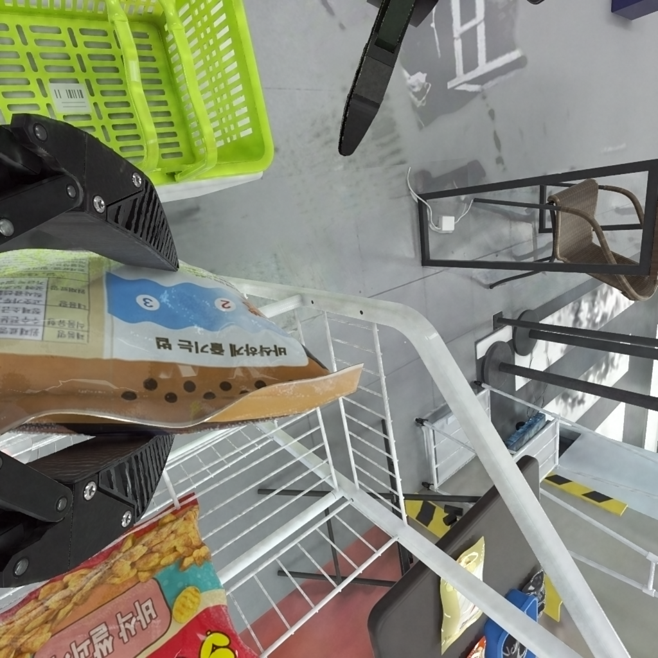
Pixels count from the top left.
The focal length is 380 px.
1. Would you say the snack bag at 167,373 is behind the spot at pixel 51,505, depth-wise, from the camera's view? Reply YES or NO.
YES.
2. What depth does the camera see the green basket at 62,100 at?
48.7 cm.
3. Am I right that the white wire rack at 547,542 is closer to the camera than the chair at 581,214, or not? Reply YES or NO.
YES.
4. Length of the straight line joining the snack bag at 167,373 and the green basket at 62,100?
53.9 cm.
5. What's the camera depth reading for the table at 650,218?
112.1 cm.
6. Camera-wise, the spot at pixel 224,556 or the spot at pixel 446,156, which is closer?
The spot at pixel 224,556.
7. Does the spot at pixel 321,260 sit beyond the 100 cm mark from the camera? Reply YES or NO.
YES.
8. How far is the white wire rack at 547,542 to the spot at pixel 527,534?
1.2 cm.
